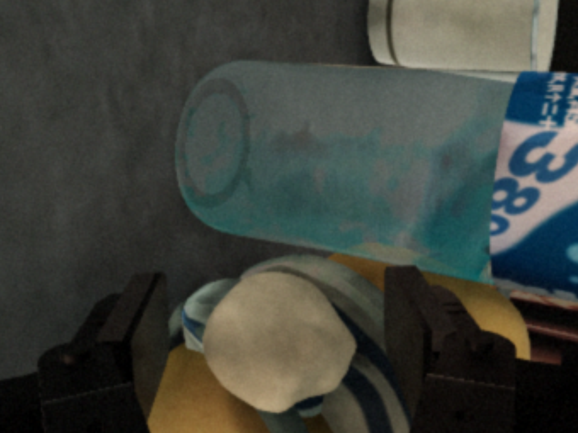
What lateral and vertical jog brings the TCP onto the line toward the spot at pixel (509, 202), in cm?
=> Right: 5.5cm / up: 2.5cm.
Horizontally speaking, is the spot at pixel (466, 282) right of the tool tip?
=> Yes.
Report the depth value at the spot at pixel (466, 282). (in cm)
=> 21.1cm.
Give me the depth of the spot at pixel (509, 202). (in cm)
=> 15.5cm.
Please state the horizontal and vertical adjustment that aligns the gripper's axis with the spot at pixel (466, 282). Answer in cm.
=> Right: 6.2cm / down: 1.5cm.
